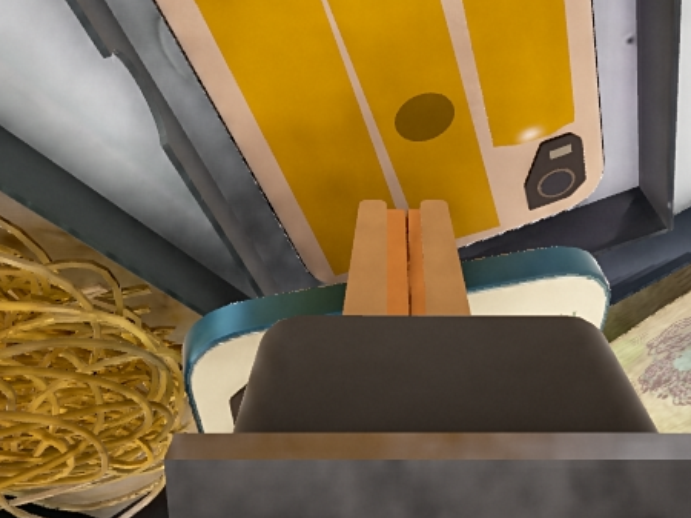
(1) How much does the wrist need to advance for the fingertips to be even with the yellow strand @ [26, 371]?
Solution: 0.3 inches
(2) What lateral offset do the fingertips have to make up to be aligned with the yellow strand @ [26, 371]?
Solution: Left: 3.1 inches
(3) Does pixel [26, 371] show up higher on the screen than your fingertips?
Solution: No
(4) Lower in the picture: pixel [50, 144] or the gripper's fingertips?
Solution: The gripper's fingertips
